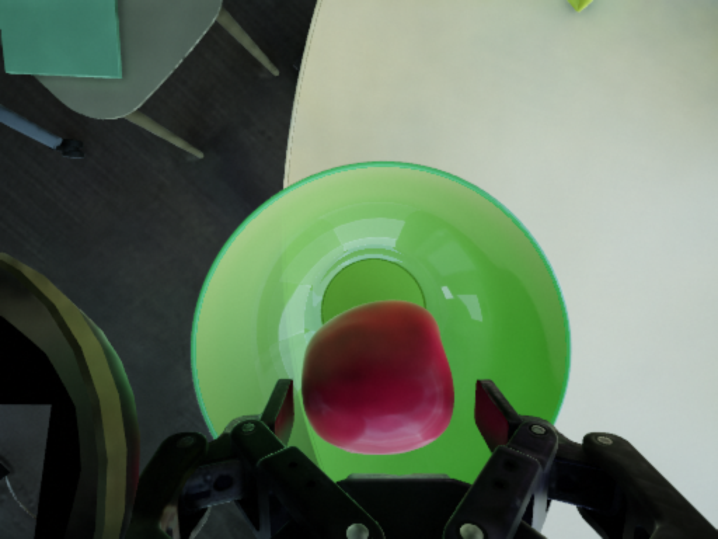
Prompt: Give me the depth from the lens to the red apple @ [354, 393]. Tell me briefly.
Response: The camera is 15.6cm from the red apple @ [354, 393].

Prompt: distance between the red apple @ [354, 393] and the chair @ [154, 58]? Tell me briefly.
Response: Roughly 91.8cm in a straight line.

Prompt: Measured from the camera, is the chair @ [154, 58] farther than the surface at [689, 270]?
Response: yes

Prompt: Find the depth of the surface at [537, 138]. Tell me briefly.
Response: Roughly 21.3cm from the viewpoint.

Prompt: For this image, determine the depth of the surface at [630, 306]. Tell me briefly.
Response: It's about 22.9cm away.

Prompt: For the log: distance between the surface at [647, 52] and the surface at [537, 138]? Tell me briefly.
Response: Best guess: 7.2cm.

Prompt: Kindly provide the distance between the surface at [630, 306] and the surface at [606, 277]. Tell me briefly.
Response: Approximately 2.5cm.

